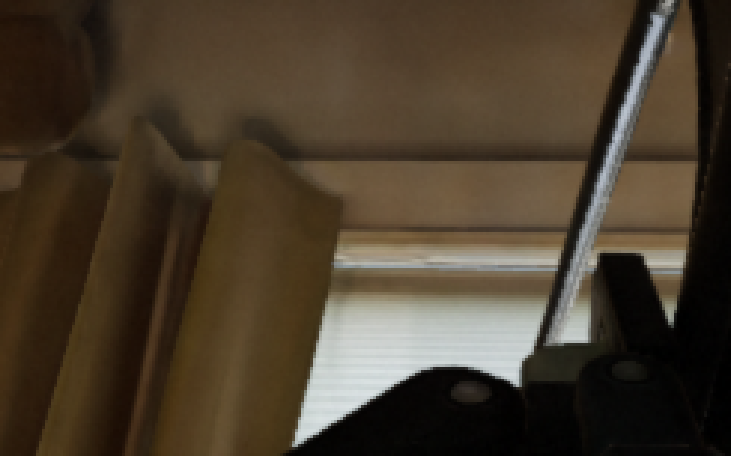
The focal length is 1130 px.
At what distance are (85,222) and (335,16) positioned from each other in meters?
0.553

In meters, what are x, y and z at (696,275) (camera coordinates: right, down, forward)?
(0.040, 0.006, 0.133)

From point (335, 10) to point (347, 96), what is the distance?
0.582 feet

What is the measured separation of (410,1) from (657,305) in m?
1.701

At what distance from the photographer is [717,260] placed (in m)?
0.130

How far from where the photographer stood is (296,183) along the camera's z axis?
148.0cm

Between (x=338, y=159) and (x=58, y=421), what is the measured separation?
629 millimetres

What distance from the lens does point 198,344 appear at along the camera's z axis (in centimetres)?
125.3

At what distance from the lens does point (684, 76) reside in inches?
65.13

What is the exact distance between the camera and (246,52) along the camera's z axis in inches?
70.74

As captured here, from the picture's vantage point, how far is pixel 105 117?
5.792ft

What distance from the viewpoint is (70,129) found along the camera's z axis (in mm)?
1525

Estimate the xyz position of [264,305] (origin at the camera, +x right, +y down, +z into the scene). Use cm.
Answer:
(-11.8, 9.1, 134.6)

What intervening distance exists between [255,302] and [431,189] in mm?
342

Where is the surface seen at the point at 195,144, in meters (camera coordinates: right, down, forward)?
(-0.251, -0.124, 1.714)

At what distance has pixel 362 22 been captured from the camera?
1.796 metres

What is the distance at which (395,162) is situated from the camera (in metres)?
1.585
